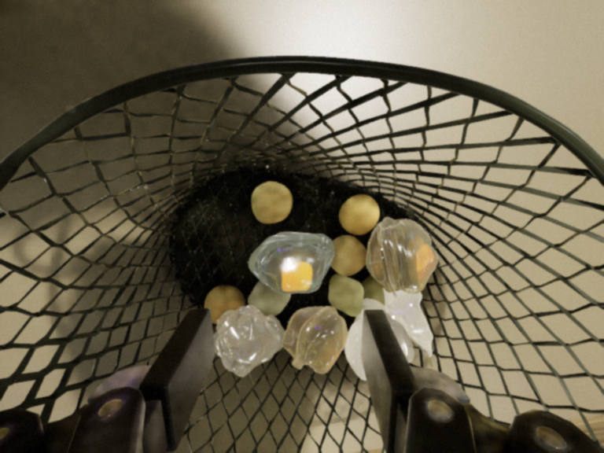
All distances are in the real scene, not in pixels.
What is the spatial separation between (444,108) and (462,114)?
0.011 metres

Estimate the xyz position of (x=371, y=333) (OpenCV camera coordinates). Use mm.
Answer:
(22, 34, 91)

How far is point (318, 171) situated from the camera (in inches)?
6.33

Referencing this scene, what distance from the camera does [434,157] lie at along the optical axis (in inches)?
6.62

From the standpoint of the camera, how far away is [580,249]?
0.183 m

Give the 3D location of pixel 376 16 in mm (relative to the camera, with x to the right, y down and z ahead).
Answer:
(39, -109, 150)

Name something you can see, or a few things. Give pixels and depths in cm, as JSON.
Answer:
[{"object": "yellow-tan disc", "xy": [265, 200], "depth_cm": 16.5}, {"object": "clear plastic package", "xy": [329, 330], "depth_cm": 15.8}, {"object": "black wire basket", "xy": [531, 112], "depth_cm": 6.3}, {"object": "packet", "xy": [291, 260], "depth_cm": 15.3}, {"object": "clear wrapper", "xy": [248, 327], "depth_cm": 16.9}, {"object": "tan disc", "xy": [347, 248], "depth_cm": 16.9}]

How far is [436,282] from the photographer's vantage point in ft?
0.553

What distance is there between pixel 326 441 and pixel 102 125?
26.7 centimetres

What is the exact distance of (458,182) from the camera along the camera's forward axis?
0.172 meters

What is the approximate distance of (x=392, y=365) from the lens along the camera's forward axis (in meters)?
0.077

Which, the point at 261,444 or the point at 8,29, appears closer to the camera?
the point at 8,29

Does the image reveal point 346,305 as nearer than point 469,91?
No

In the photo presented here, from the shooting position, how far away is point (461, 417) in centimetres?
5.9

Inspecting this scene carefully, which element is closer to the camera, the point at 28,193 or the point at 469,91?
the point at 469,91

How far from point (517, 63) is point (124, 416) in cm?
22.0

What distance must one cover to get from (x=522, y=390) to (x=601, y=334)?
65 millimetres

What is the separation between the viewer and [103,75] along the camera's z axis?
0.157 meters
